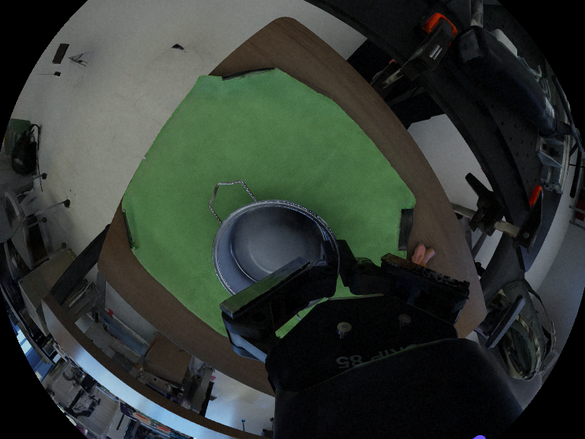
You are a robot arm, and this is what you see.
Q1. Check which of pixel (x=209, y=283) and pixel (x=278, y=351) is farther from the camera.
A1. pixel (x=209, y=283)

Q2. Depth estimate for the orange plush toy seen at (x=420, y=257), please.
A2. approx. 207 mm

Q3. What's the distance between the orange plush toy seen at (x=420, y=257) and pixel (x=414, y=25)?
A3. approx. 256 mm

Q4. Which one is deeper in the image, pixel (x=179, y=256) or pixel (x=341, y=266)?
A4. pixel (x=179, y=256)

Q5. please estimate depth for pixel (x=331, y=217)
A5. approx. 201 mm

